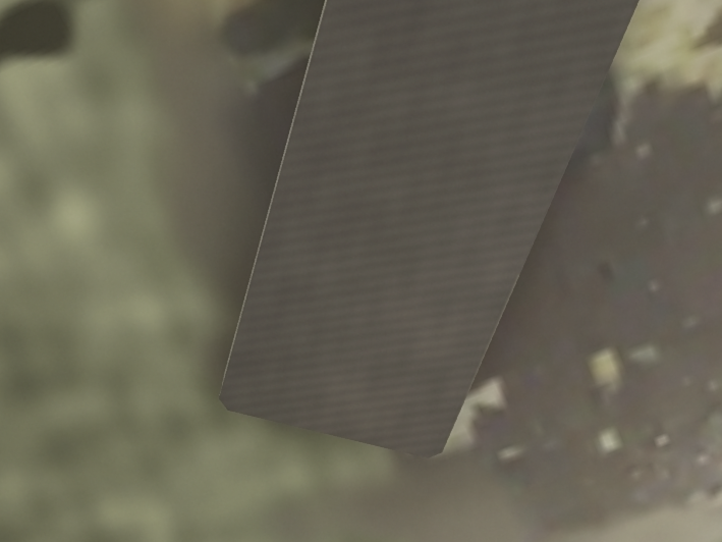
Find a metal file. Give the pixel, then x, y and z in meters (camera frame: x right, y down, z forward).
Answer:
(413,89), at (0.004, -0.013, 0.077)

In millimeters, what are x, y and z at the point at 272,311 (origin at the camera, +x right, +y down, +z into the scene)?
(-7, 3, 87)

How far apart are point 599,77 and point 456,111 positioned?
0.01 m

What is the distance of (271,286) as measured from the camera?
0.09 meters

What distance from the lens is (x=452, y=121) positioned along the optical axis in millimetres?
78

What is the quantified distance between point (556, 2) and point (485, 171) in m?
0.01

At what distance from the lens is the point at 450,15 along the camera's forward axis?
7.4cm

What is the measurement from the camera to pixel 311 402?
0.09 meters

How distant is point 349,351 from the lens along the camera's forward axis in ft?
0.29

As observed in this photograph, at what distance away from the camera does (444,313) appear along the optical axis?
87 mm

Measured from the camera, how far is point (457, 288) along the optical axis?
86 mm

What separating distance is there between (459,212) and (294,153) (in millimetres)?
13

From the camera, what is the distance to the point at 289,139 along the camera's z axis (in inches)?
3.12

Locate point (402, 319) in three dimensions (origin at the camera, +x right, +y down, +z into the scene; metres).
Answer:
(0.003, 0.004, 0.087)
